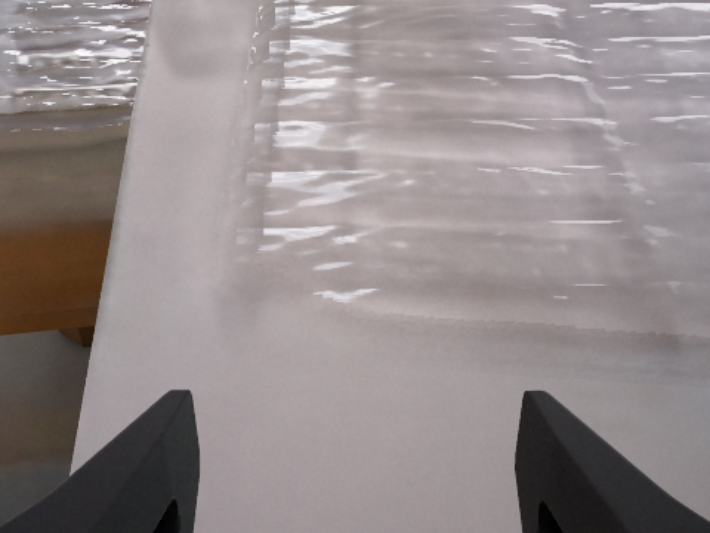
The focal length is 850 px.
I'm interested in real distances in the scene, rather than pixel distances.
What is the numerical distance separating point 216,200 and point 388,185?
0.08 metres

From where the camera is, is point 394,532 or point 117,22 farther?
point 117,22

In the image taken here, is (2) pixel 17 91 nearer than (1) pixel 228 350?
No

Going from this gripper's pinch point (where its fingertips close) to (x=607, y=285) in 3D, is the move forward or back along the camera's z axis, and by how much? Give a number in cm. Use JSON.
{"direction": "forward", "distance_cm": 24.3}

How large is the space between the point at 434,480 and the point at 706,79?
29.9 cm

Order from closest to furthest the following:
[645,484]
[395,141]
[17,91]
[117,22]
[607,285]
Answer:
1. [645,484]
2. [607,285]
3. [395,141]
4. [17,91]
5. [117,22]

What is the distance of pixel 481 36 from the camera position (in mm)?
498

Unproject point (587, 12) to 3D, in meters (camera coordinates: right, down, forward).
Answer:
(0.142, -0.155, 0.523)

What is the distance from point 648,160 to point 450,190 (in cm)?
10.5

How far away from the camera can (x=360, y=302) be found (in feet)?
1.14

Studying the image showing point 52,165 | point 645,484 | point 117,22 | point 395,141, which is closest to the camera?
point 645,484

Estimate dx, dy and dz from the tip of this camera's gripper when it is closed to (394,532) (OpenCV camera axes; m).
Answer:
(0.013, 0.067, 0.167)

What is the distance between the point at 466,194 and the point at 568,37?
16.4 cm

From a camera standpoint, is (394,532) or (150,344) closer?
(394,532)

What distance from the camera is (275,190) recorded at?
15.49 inches

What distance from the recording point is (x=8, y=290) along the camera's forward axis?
789mm

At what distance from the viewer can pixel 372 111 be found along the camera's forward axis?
0.44 meters

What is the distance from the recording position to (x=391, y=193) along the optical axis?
1.298ft

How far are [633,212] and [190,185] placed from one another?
20.7 centimetres

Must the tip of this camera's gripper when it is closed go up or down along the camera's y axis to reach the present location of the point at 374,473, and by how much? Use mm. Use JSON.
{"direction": "down", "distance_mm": 51}

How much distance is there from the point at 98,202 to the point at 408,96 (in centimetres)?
52.3

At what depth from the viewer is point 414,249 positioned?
369 mm

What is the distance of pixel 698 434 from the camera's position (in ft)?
1.04

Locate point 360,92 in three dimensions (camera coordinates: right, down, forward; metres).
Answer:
(0.003, -0.092, 0.452)

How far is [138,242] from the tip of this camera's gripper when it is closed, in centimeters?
27.7

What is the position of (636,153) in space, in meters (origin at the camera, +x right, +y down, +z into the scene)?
(0.140, -0.056, 0.427)

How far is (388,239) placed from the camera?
14.72 inches
